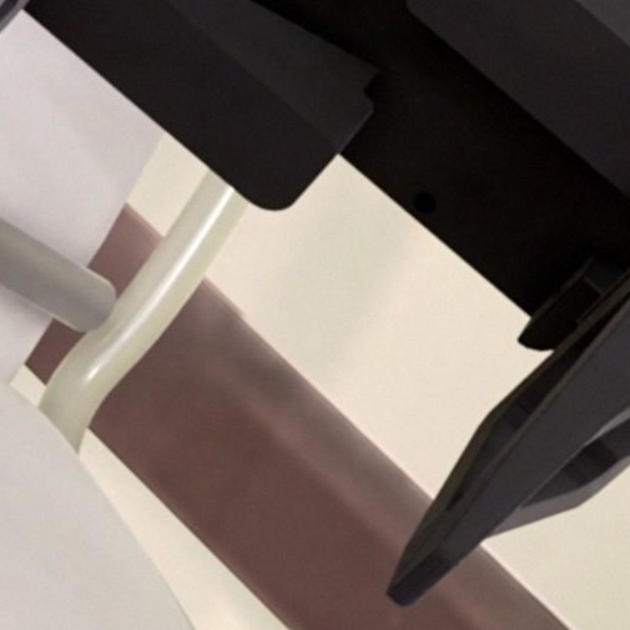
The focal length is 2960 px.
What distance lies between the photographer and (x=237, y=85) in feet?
1.477

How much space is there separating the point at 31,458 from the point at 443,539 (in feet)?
2.143

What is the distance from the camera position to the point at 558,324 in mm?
468

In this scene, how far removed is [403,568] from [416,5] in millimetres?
86

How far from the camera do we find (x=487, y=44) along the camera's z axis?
428 millimetres

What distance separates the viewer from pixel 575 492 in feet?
1.447

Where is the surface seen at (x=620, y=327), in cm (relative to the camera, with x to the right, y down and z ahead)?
(4.1, 0.2, 40.1)

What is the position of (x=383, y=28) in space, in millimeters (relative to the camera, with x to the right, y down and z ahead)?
(11, -45, 460)

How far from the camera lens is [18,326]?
1127 millimetres

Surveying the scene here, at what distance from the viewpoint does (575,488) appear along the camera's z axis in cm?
43.9

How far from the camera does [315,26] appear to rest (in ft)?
1.527

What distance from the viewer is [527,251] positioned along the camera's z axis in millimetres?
473

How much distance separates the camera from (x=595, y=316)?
0.436 meters

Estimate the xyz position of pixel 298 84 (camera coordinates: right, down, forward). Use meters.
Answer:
(-0.002, -0.035, 0.452)
